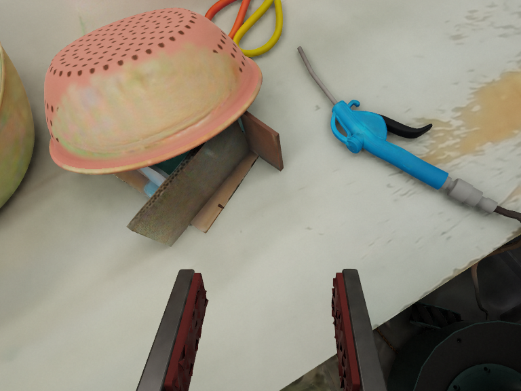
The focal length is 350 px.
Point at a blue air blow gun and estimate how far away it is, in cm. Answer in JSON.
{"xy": [358, 122], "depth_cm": 40.7}
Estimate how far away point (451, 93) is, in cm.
43.9
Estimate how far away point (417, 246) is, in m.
0.391
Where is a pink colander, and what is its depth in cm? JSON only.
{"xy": [197, 74], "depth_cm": 29.5}
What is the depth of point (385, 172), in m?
0.413
